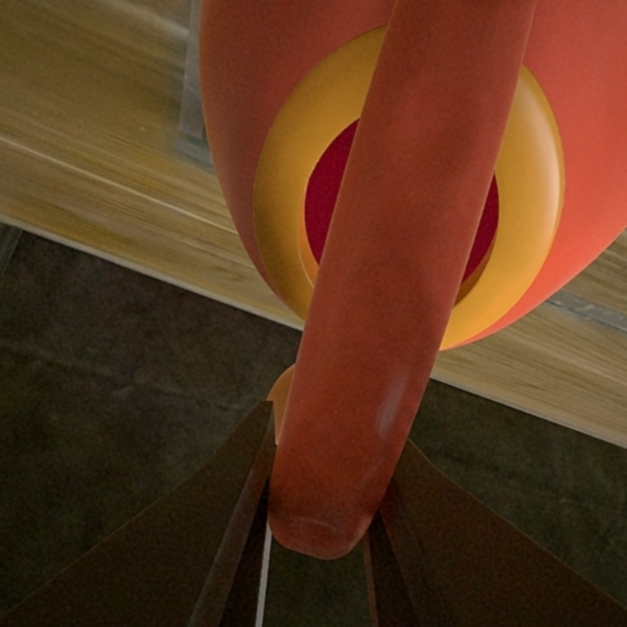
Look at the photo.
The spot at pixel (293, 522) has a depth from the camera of 3.0in.
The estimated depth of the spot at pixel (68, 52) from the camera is 10.9in.
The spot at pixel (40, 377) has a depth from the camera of 21.5in.
